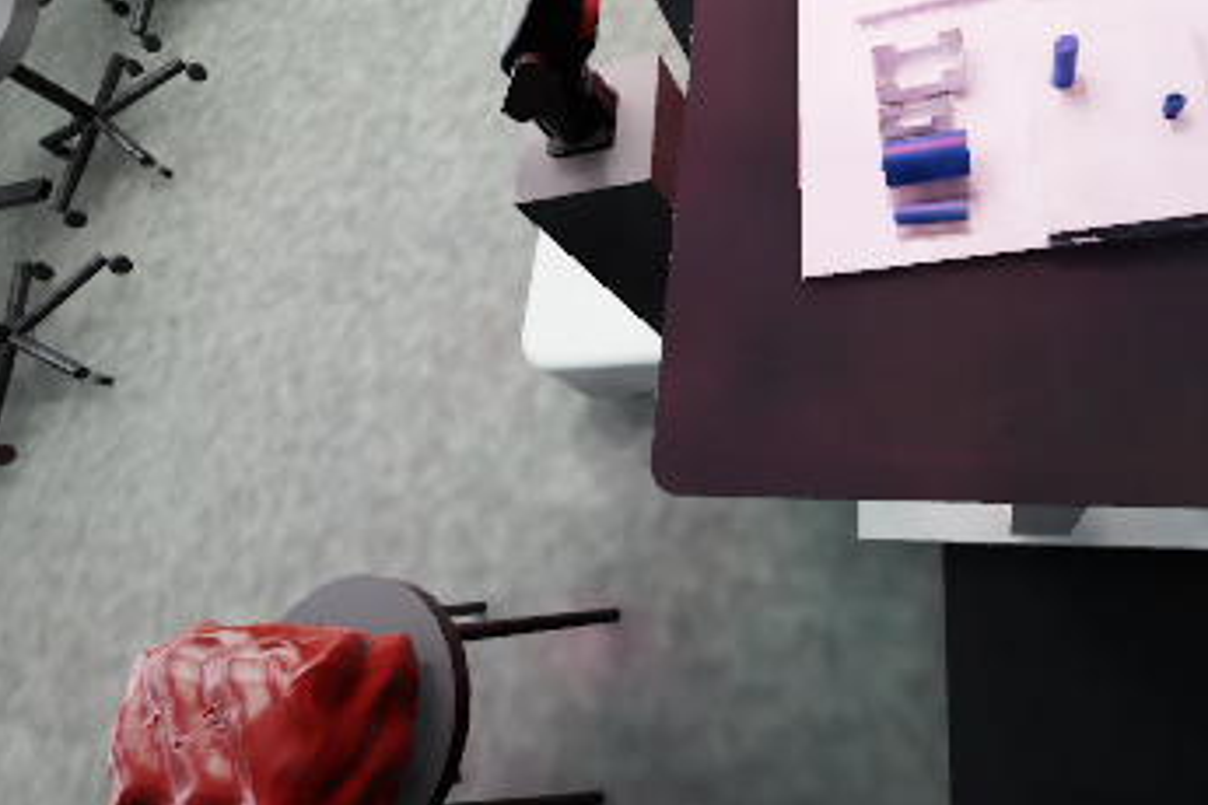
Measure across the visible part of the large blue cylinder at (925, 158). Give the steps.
Real span ≈ 6.1 cm
Edge pixels: (878, 166), (969, 152)
Apparent span = √((969 - 878)² + (166 - 152)²) = 92 px
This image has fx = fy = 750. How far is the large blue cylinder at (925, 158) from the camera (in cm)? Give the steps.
Distance from the camera = focal length · real span / apparent span = 750 · 6.1 / 92 = 49.7 cm
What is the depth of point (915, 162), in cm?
52.4
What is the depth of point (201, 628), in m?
0.812
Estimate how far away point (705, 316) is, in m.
0.581
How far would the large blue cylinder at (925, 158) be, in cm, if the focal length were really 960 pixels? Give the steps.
Distance from the camera = focal length · real span / apparent span = 960 · 6.1 / 92 = 63.7 cm
